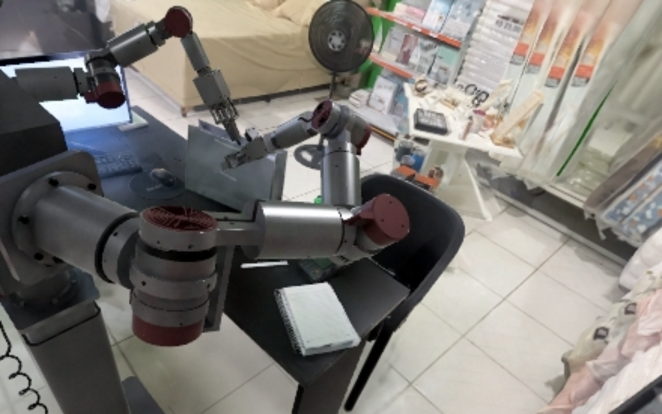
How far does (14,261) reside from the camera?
1.656 ft

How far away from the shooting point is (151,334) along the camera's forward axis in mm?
463

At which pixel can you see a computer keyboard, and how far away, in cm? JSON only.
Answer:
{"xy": [118, 164], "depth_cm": 142.8}

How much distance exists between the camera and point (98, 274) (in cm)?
48.1

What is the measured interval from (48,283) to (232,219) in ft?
1.760

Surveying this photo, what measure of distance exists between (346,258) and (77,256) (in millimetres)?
392

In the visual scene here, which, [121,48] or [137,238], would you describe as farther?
[121,48]

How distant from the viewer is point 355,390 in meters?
1.540

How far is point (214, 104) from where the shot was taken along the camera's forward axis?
1.257 metres

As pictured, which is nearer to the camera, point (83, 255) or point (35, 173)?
point (83, 255)

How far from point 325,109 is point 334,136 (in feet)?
0.171

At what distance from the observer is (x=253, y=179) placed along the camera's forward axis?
1.302m

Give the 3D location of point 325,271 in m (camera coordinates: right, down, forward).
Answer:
(-0.027, 0.195, 1.163)

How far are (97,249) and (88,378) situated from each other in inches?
27.14

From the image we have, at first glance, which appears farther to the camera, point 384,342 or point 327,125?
point 384,342

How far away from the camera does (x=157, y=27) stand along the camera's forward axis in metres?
1.096

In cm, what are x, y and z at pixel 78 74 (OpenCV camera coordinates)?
(-65.4, -33.2, 101.8)

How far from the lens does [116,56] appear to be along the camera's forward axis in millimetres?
1072

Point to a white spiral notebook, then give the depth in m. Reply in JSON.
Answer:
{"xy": [304, 309], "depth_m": 1.042}
